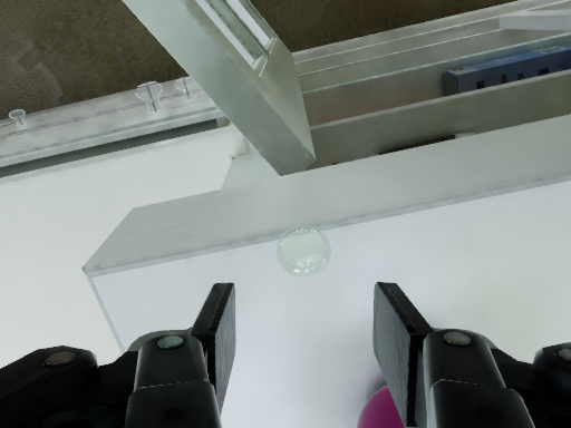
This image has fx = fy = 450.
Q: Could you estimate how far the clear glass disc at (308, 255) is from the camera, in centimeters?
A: Close to 15.3 centimeters.
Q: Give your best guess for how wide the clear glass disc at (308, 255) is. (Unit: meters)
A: Around 0.019 meters, I'd say.
